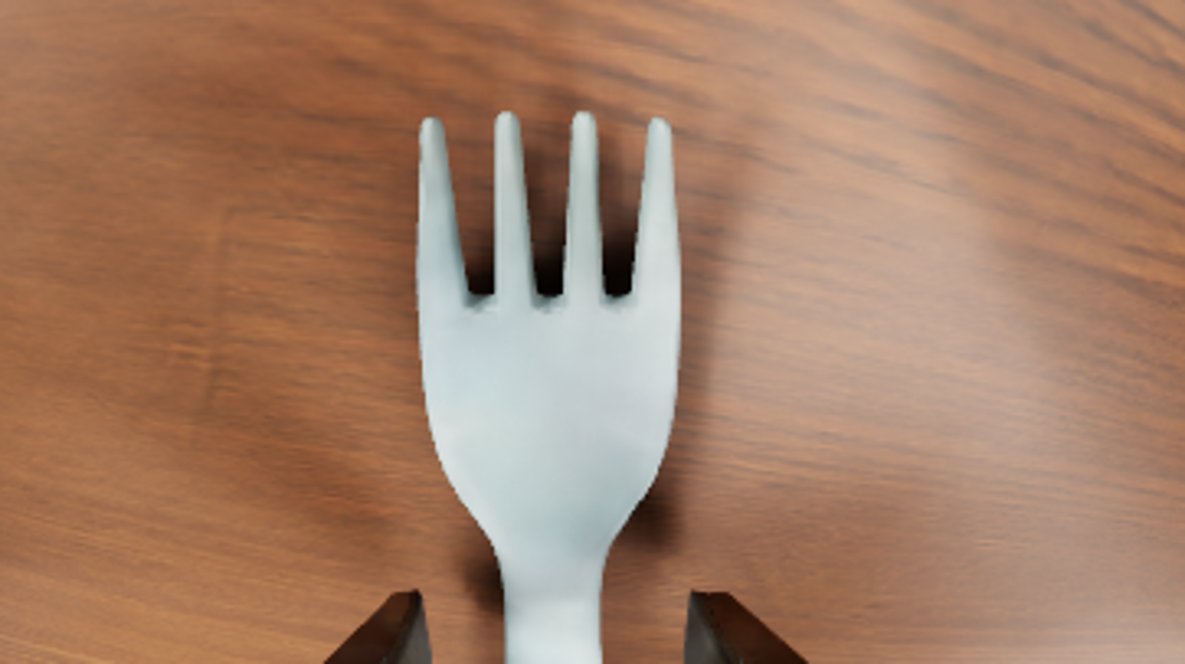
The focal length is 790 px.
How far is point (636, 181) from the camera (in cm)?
6.8
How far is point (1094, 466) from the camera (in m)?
0.098
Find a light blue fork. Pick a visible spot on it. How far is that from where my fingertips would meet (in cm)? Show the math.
Where the fingertips would meet: pixel (565, 629), depth ≈ 10.1 cm
Light blue fork: pixel (509, 377), depth ≈ 7.9 cm
Ahead = object depth - fingertip depth = 7.9 - 10.1 = -2.2 cm
Right of the fingertips ≈ -0.5 cm
Down from the fingertips ≈ -3.3 cm
Straight-line distance = √(ahead² + right² + down²) = √((-2.2)² + (-0.5)² + (-3.3)²) = 4.0 cm
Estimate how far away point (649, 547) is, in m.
0.105
